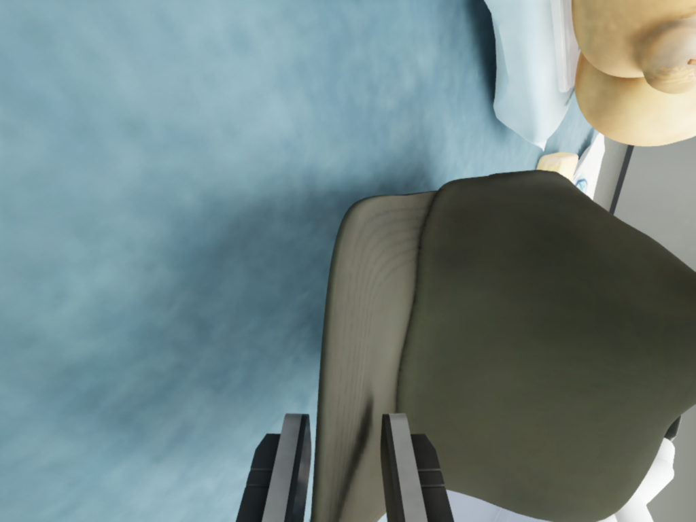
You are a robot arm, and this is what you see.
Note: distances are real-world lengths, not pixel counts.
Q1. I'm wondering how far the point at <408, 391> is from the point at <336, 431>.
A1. Best guess: 2.7 in.

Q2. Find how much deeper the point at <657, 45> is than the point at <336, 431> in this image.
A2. Close to 2.5 in.

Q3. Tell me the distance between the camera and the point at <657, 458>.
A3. It's 42.8 in away.

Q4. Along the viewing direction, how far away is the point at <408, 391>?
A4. I'd say 5.4 in.

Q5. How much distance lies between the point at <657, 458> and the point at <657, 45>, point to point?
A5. They're about 56.1 in apart.

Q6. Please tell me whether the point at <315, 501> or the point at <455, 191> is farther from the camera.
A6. That's the point at <455, 191>.

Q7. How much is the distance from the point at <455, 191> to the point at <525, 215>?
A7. Roughly 1.2 in in a straight line.

